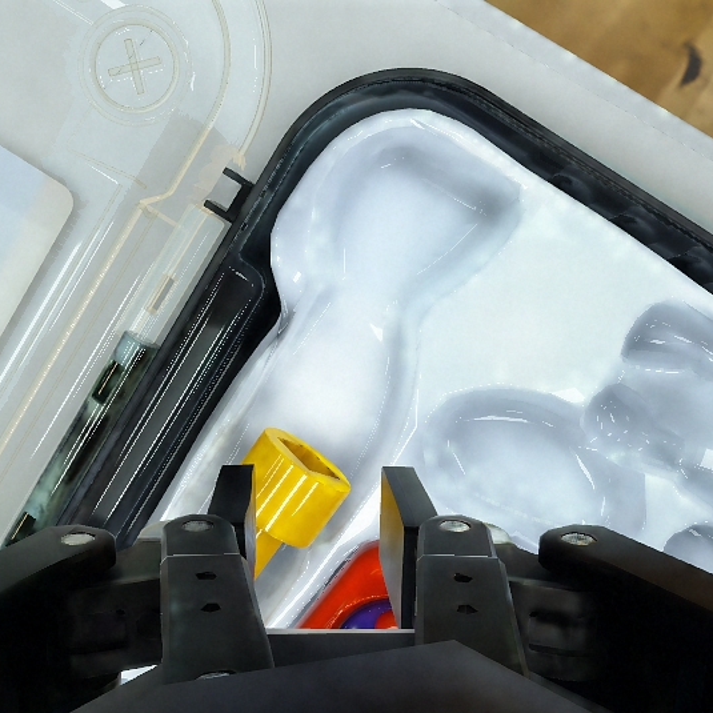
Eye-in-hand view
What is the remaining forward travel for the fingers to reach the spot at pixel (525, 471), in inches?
2.4 inches
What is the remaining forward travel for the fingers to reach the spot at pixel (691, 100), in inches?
8.2 inches
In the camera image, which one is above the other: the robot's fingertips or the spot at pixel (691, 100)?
the spot at pixel (691, 100)
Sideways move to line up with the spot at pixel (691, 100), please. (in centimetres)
16.3 centimetres to the right
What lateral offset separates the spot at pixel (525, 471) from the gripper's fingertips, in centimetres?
6.2 centimetres to the right
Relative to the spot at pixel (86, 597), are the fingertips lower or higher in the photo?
higher
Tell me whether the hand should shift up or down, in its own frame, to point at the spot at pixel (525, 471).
down
